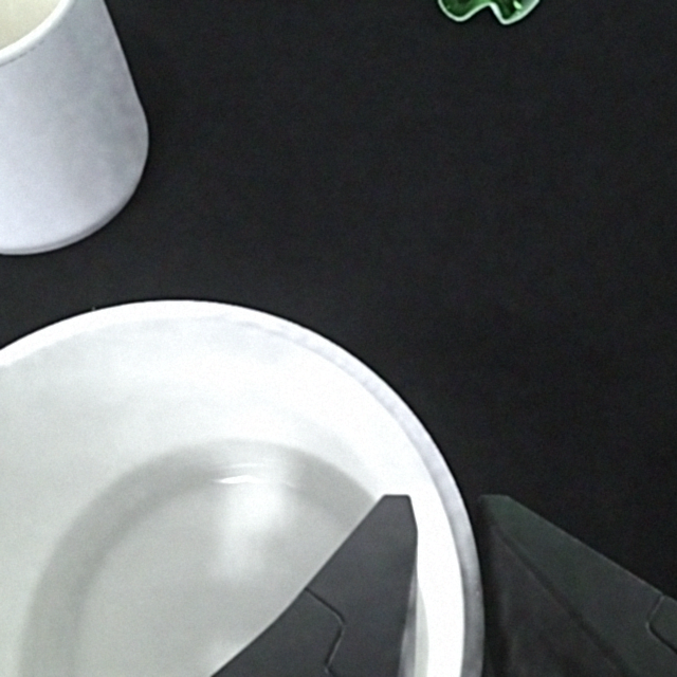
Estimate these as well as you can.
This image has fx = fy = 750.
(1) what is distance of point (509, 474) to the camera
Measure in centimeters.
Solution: Approximately 25.9 cm.
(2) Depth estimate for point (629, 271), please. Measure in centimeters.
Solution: Approximately 29.6 cm.
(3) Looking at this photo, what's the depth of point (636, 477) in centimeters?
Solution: Approximately 26.1 cm.
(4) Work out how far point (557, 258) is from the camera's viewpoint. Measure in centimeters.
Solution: Approximately 29.7 cm.
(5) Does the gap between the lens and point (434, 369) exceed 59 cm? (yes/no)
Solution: No.
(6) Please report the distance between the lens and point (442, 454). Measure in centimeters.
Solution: Approximately 26.1 cm.
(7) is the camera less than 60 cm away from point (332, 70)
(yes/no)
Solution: Yes.
